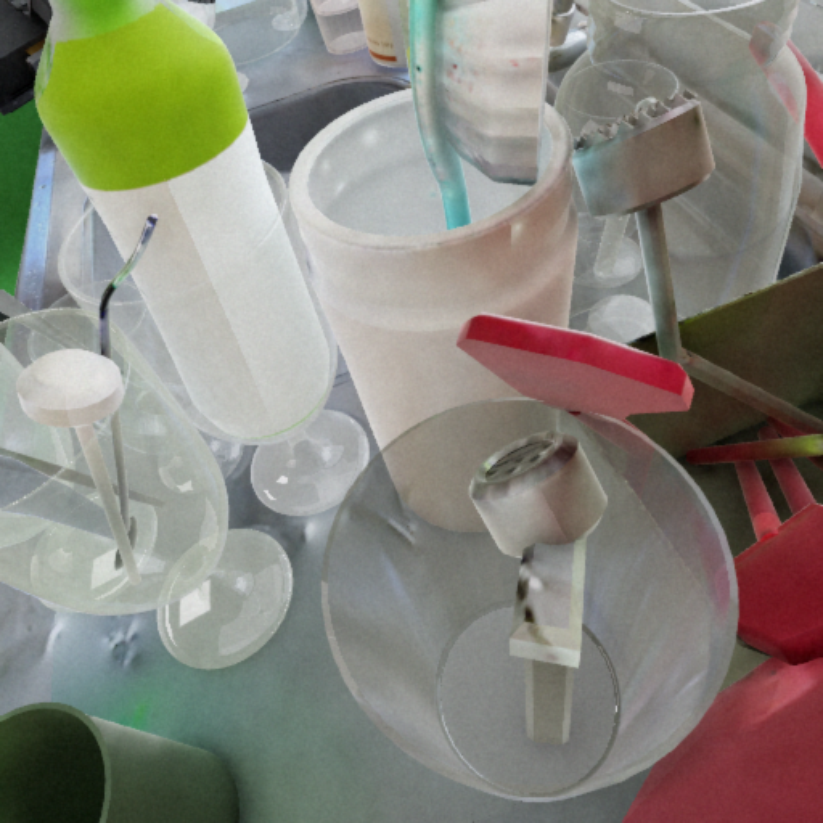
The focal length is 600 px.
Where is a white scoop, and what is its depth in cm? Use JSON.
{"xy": [73, 396], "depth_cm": 16.1}
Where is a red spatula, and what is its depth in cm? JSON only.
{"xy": [547, 378], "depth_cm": 13.2}
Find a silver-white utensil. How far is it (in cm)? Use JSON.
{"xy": [547, 528], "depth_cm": 15.5}
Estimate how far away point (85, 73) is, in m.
0.170
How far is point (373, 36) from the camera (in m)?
0.646
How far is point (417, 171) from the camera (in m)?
0.259
